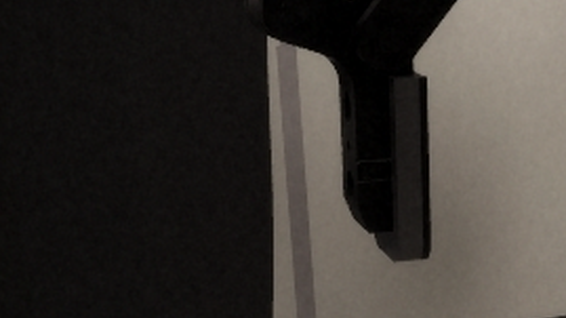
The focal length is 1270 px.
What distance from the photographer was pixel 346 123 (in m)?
0.257

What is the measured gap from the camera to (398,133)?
0.246 meters

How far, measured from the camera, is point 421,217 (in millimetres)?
249

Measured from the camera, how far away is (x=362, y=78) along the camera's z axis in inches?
9.71

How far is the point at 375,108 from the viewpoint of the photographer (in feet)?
0.814

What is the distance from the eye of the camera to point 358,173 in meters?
0.250
